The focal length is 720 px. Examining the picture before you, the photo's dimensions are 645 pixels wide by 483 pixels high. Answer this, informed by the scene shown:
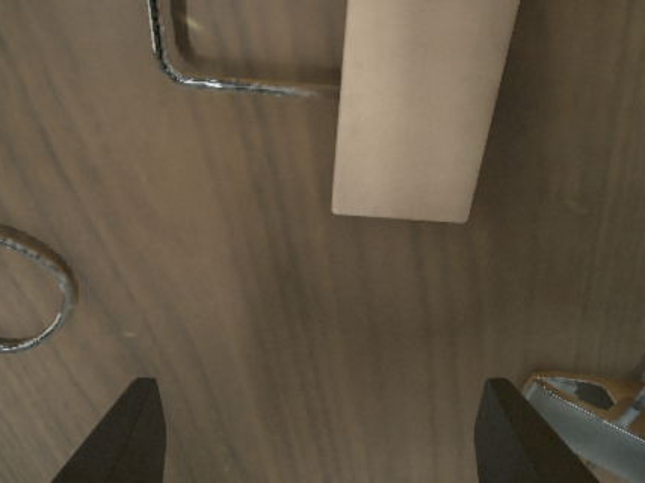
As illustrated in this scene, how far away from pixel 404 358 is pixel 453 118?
0.312 feet

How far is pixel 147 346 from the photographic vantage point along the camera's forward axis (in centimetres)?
20.2

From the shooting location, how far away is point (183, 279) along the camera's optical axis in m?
0.186

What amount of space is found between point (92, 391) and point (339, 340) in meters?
0.077

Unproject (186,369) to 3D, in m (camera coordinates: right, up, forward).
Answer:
(-0.040, -0.037, 0.208)

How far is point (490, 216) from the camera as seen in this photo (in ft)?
0.571

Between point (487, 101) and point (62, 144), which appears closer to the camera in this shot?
point (487, 101)

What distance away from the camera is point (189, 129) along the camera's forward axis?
157 millimetres

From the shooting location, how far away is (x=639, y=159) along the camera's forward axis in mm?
164

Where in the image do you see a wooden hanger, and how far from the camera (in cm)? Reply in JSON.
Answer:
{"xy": [56, 270], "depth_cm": 17.7}

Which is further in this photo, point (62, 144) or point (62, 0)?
point (62, 144)

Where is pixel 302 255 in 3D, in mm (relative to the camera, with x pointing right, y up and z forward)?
(-5, -4, 181)

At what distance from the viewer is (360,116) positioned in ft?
0.430

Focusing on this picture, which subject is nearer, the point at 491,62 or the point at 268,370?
the point at 491,62

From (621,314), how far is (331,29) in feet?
0.375

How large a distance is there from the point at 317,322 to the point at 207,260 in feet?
0.119

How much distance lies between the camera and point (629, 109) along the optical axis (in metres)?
0.156

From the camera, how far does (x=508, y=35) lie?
119mm
